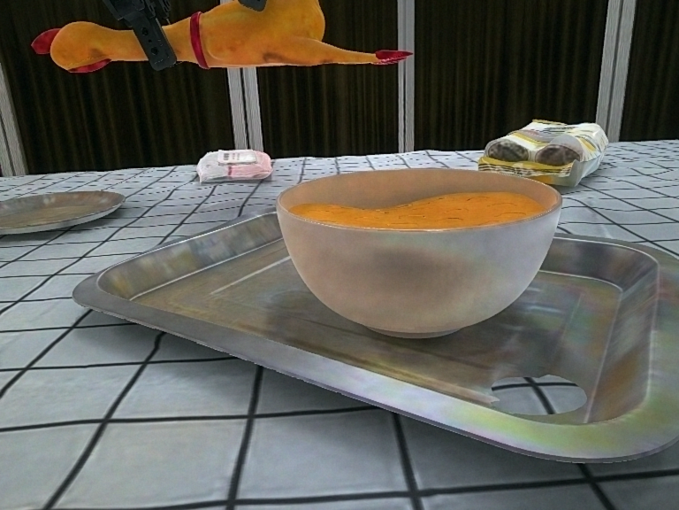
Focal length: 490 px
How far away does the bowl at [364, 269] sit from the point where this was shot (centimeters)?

It's 16.2 centimeters away.

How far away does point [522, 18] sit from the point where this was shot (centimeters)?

It's 102.7 centimeters away.

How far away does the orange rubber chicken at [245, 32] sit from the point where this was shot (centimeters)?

It's 41.2 centimeters away.

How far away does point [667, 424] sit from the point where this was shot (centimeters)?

It's 11.9 centimeters away.

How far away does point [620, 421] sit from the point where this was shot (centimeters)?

It's 12.0 centimeters away.

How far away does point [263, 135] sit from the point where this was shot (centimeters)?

It's 99.2 centimeters away.

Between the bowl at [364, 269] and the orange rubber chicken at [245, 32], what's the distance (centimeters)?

Just about 32.6 centimeters.

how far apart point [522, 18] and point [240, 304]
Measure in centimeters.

approx 103.9 centimeters

